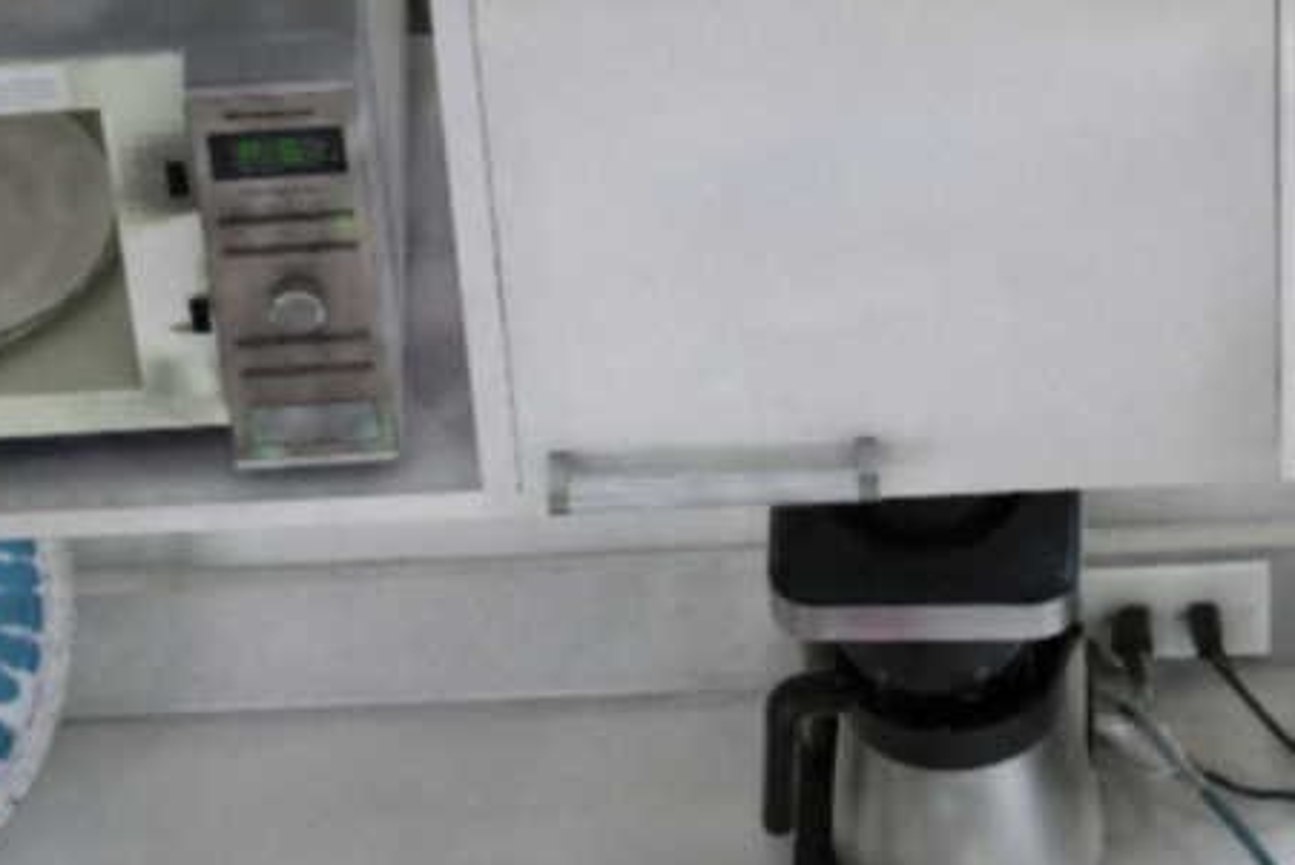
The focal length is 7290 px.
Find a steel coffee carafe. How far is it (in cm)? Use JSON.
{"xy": [1023, 854], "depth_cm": 413.9}
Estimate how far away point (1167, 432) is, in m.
3.755
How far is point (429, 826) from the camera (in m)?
4.344
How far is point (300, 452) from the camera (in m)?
3.798
